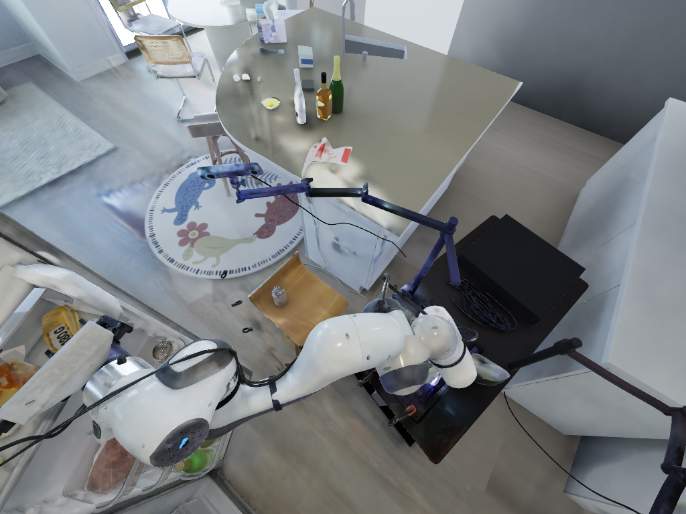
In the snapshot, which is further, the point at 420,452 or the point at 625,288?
the point at 420,452

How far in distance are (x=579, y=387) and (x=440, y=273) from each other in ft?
2.681

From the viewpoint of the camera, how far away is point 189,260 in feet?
7.502

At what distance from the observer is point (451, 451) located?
1.698 meters

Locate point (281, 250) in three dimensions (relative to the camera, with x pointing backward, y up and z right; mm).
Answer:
(-2362, 53, -514)

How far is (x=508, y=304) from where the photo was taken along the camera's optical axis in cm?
137.8

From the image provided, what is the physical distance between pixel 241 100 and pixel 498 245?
5.995 feet

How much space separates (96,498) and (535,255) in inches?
72.60

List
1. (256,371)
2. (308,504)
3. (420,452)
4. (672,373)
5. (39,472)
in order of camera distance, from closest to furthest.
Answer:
1. (39,472)
2. (672,373)
3. (308,504)
4. (420,452)
5. (256,371)

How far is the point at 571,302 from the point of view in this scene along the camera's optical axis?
1415mm

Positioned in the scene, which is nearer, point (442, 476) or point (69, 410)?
point (69, 410)

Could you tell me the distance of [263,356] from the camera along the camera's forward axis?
1939mm

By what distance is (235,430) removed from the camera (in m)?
1.717

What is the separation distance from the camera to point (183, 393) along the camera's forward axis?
401 millimetres

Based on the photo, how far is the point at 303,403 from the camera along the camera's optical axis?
1.801 metres

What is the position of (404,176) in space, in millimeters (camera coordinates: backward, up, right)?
(-1582, 449, 345)

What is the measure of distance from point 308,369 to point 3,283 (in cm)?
48.8

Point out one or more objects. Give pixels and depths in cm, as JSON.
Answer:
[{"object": "bag", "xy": [327, 152], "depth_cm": 164.1}]
